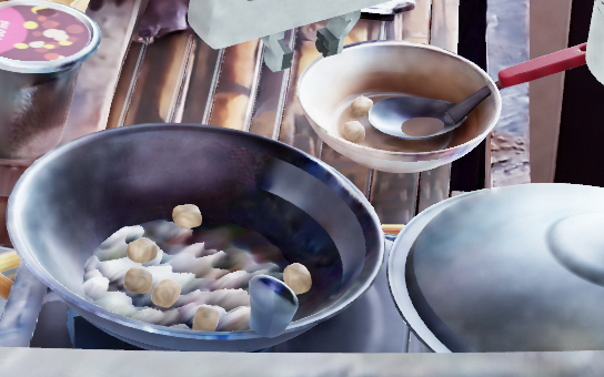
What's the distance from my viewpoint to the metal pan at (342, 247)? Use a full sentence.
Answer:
The distance from the camera to the metal pan at (342, 247) comes out to 1.5 metres.
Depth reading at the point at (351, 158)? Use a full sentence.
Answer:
The point at (351, 158) has a depth from the camera of 1.9 metres.
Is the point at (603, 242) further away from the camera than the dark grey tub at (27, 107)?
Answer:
no
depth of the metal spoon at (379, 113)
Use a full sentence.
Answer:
The distance between the lens and the metal spoon at (379, 113) is 1.9 metres.
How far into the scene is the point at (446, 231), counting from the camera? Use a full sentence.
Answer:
The camera sees the point at (446, 231) at a depth of 1.3 metres.
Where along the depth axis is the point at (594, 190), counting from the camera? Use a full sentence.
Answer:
In this image, the depth of the point at (594, 190) is roughly 1.3 metres.
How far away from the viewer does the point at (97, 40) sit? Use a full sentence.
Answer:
The camera is separated from the point at (97, 40) by 1.8 metres.
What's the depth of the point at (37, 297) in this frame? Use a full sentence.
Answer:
The estimated depth of the point at (37, 297) from the camera is 1.6 metres.
